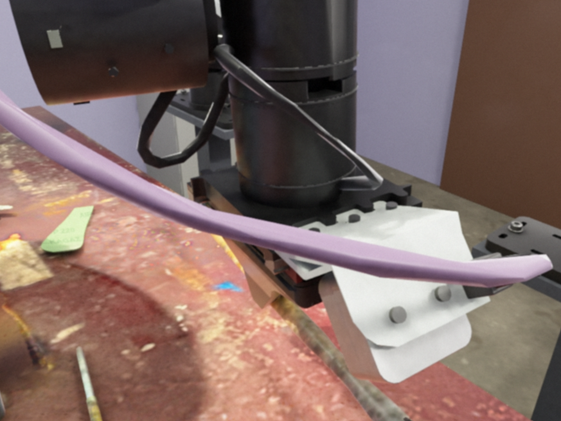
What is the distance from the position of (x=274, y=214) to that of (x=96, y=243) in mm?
284

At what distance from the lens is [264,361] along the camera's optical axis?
31.5cm

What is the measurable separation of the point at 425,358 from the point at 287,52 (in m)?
0.121

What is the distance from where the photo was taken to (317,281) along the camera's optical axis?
20.5 cm

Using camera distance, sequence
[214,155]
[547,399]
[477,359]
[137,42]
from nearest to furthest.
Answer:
[137,42], [547,399], [214,155], [477,359]

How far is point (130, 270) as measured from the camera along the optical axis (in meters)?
0.408

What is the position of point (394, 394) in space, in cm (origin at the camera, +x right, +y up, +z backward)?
(6.8, -11.0, -28.9)

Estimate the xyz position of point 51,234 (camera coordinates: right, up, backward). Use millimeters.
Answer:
(-208, -22, -458)

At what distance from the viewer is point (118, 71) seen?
16.8 cm

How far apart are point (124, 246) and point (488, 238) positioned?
32.3 centimetres

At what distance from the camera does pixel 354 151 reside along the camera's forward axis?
0.224 m

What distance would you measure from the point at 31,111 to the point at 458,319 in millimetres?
818

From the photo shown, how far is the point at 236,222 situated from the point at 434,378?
0.810 ft

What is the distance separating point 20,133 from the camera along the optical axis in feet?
0.348

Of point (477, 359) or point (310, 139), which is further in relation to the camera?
point (477, 359)

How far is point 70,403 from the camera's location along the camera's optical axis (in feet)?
0.949

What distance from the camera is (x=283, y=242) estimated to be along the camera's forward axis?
9.9cm

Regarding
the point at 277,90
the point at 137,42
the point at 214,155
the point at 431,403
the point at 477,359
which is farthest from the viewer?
the point at 477,359

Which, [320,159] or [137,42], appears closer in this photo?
[137,42]

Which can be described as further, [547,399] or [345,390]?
[547,399]

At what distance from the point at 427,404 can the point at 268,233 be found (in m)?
0.230

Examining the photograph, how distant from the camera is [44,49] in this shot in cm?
16.0

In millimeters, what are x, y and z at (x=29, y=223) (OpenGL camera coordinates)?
(-239, -12, -482)
